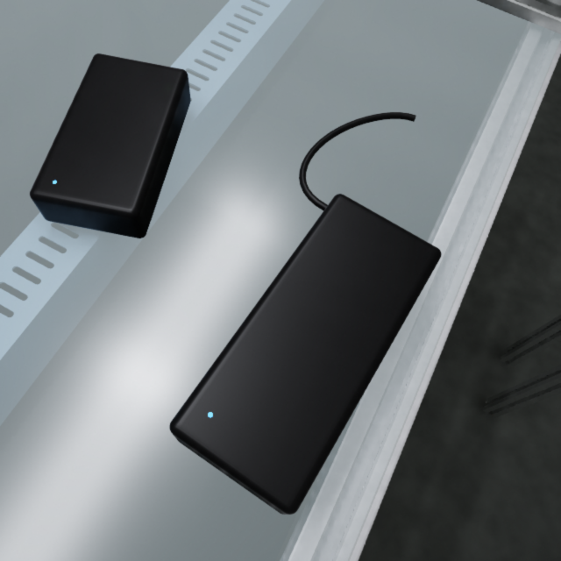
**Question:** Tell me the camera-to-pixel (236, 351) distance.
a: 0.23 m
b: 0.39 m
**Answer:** a

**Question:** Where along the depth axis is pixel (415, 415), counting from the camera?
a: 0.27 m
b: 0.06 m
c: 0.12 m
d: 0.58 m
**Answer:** a

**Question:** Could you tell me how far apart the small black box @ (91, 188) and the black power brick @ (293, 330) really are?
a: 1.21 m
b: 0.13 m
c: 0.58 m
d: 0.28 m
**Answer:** b

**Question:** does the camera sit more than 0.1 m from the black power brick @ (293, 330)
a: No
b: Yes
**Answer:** b

